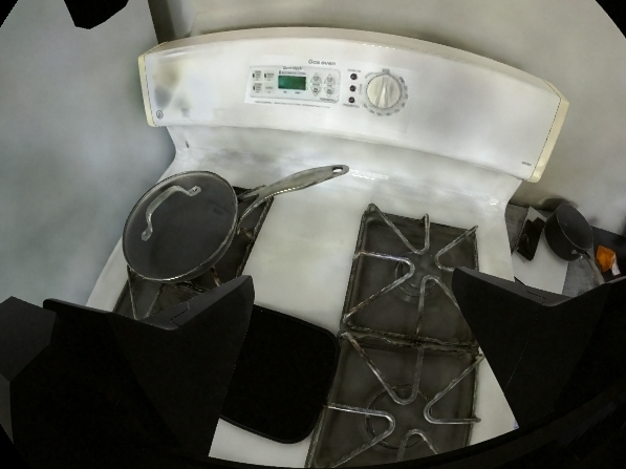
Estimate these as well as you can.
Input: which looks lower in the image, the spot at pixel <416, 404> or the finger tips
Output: The spot at pixel <416, 404>.
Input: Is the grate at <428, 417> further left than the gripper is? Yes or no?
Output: No.
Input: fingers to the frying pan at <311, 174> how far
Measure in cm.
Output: 28.7 cm.
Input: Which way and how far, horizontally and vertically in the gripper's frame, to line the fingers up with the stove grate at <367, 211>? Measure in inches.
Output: 2.4 in to the right, 2.0 in down.
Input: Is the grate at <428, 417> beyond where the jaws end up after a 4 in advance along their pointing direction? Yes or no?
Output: No.
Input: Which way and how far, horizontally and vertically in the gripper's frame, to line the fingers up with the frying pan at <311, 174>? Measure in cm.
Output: 3.2 cm to the left, 2.1 cm up.
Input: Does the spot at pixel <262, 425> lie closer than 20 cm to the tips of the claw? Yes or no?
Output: No.
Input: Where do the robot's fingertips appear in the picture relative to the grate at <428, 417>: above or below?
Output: Above.
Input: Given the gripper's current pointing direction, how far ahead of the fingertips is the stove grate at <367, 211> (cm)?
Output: 36.4 cm.
